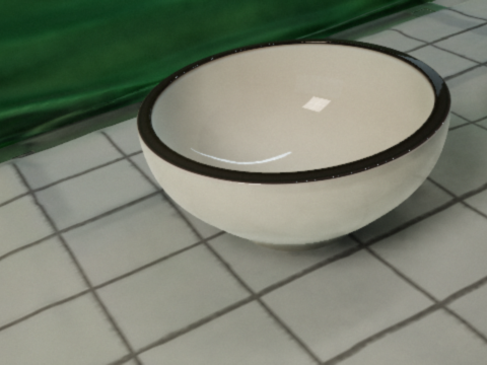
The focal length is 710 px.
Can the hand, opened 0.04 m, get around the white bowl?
No.
